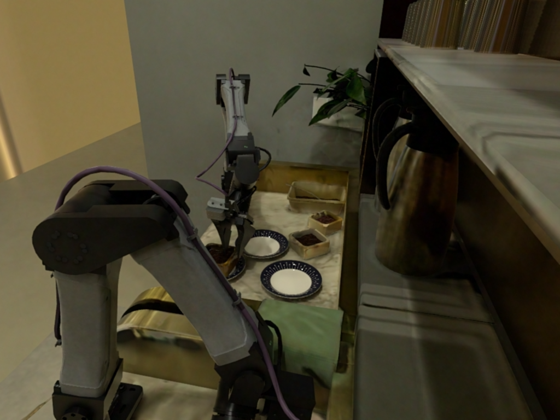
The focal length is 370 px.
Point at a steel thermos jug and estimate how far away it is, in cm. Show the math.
Location: (421, 196)
Edge pixels: (378, 199), (456, 202)
Size in pixels = √((456 − 378)² + (202 − 199)²) = 78 px
Physical size ≈ 12.8 cm
Depth = focal length × physical size / size in pixels = 370 × 12.8 / 78 = 60.7 cm
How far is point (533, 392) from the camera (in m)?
0.469
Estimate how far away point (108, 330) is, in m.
0.440
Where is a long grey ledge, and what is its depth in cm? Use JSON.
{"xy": [377, 284], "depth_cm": 65.3}
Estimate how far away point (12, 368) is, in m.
1.582
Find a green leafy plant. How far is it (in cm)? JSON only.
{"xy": [349, 89], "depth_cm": 87.0}
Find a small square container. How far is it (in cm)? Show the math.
Location: (307, 247)
Edge pixels: (290, 247), (327, 238)
Size in pixels = √((327 − 290)² + (247 − 238)²) = 38 px
Physical size ≈ 10.6 cm
Depth = focal length × physical size / size in pixels = 370 × 10.6 / 38 = 103.2 cm
